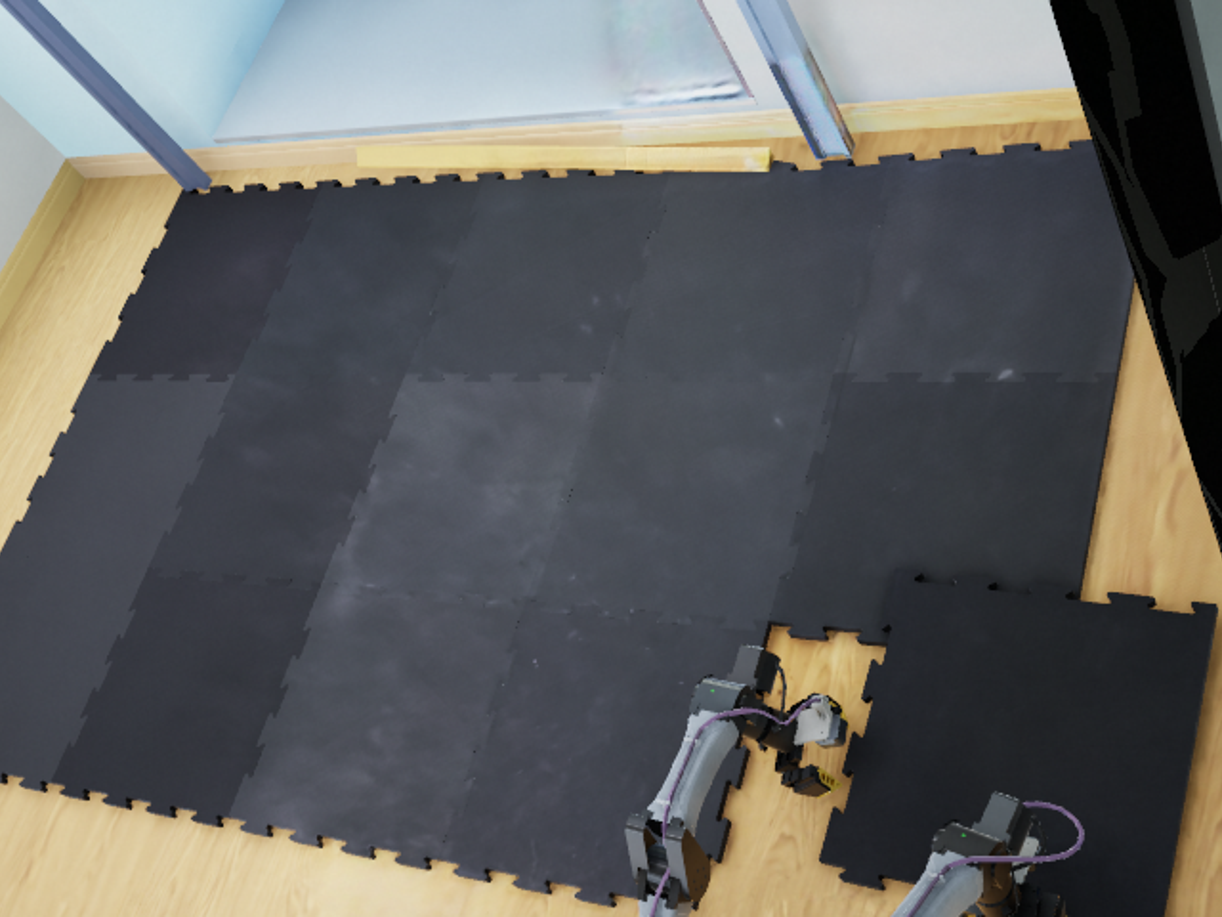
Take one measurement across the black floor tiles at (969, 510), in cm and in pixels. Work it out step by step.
True span: about 46.7 cm
Endpoints: (810, 510), (1095, 510)
Apparent span = 1095 - 810 = 285 px
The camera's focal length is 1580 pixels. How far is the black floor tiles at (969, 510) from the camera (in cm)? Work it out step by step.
Distance from the camera = focal length * true span / apparent span = 1580 * 46.7 / 285 = 258.9 cm
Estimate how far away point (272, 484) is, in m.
3.283
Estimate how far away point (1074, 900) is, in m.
2.138
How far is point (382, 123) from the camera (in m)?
3.623
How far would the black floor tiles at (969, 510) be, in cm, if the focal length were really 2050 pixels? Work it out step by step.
Distance from the camera = focal length * true span / apparent span = 2050 * 46.7 / 285 = 335.9 cm
